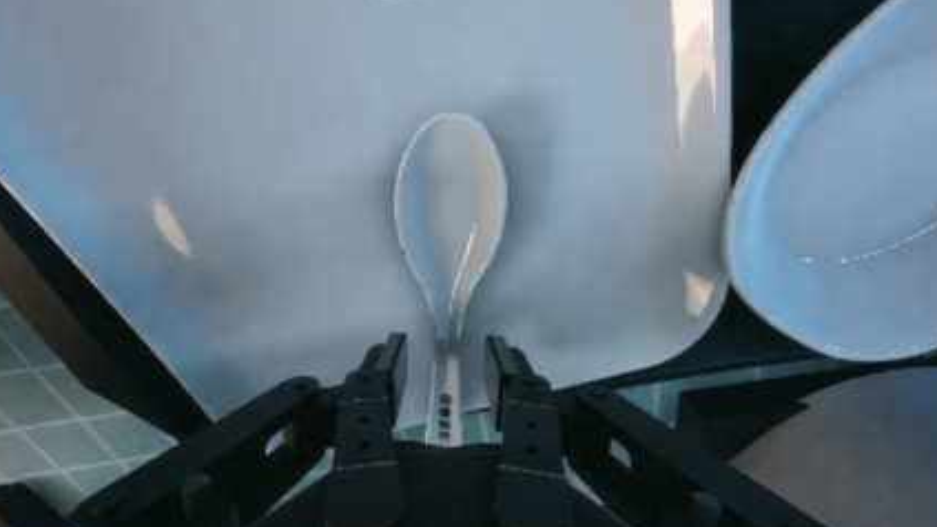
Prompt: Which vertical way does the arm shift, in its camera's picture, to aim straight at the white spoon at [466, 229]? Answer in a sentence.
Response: It has to go up to point at the white spoon.

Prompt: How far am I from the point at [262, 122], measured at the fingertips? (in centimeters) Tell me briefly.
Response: About 11.2cm.

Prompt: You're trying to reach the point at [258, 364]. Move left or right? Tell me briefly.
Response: Left for the point at [258, 364].

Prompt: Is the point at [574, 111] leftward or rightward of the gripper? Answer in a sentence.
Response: Pretty sure it's right.

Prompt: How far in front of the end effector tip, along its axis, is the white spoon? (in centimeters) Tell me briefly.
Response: About 1.2cm.

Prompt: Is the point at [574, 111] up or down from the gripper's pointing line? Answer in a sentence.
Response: In the tool frame, the vertical direction toward the point at [574, 111] is up.

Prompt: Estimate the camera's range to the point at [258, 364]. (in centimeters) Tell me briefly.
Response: Maybe 18.7cm.

